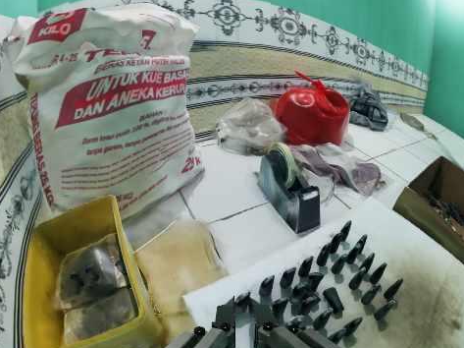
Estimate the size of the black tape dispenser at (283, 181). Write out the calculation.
Physical span ≈ 17.5 cm
Opposite edges: (264, 155), (317, 226)
Apparent span = sqrt((317 - 264)^2 + (226 - 155)^2) = 89 px
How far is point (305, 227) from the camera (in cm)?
38.5
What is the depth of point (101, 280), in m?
0.236
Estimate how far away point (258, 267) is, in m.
0.198
